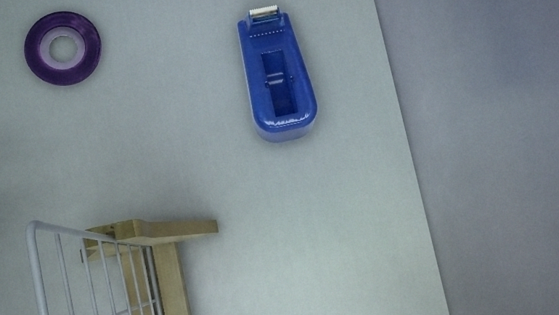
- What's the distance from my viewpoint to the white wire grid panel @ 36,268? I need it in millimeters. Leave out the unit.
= 314
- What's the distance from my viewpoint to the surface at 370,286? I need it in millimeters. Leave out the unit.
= 685
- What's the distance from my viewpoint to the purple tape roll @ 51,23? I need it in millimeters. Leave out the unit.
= 705
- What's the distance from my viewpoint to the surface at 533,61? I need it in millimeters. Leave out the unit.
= 390
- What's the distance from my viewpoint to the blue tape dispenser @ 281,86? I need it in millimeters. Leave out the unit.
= 702
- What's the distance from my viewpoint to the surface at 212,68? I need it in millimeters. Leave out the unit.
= 710
